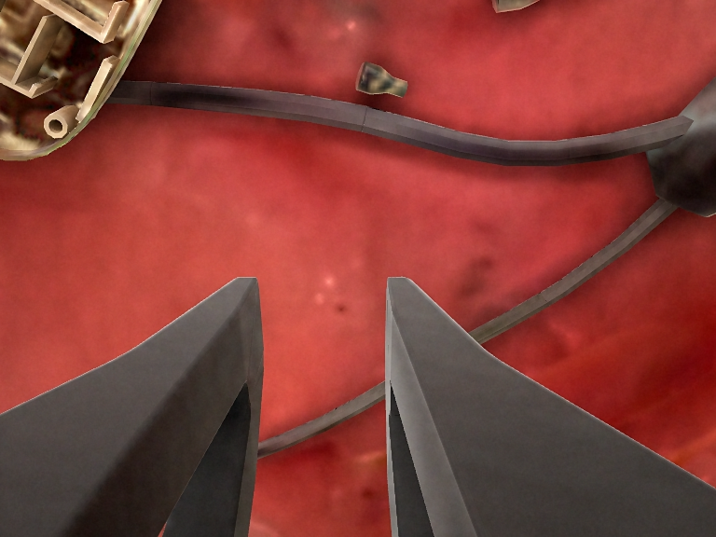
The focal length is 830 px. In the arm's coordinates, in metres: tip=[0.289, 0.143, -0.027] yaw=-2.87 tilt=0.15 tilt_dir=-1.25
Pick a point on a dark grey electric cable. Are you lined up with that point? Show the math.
Dark grey electric cable: pixel (684, 147)
Where the gripper would land: (337, 174)
Error right in the picture ≈ 0.066 m
Error up in the picture ≈ 0.009 m
Picture right, in the arm's axes = (cos(yaw), sin(yaw)) = (cos(-2.87), sin(-2.87)) = (-0.963, -0.268)
Picture up, in the arm's axes = (-sin(yaw), cos(yaw)) = (0.268, -0.963)
Move = error right · picture right + error up · picture up = 0.066 · (-0.963, -0.268) + 0.009 · (0.268, -0.963) = (-0.061, -0.026) m
New position = tip + move = (0.289, 0.143) + (-0.061, -0.026) = (0.228, 0.117) m
Length of the move = √((-0.061)² + (-0.026)²) = 0.066 m
Lined up (within 0.02 m)? 0.066 ≥ 0.02, so no
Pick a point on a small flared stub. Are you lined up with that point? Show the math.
Small flared stub: pixel (386, 83)
Where the gripper would land: (337, 174)
Error right in the picture ≈ 0.009 m
Error up in the picture ≈ 0.019 m
Picture right, in the arm's axes = (cos(yaw), sin(yaw)) = (cos(-2.87), sin(-2.87)) = (-0.963, -0.268)
Picture up, in the arm's axes = (-sin(yaw), cos(yaw)) = (0.268, -0.963)
Move = error right · picture right + error up · picture up = 0.009 · (-0.963, -0.268) + 0.019 · (0.268, -0.963) = (-0.004, -0.021) m
New position = tip + move = (0.289, 0.143) + (-0.004, -0.021) = (0.285, 0.122) m
Length of the move = √((-0.004)² + (-0.021)²) = 0.021 m
Lined up (within 0.02 m)? 0.021 ≥ 0.02, so no
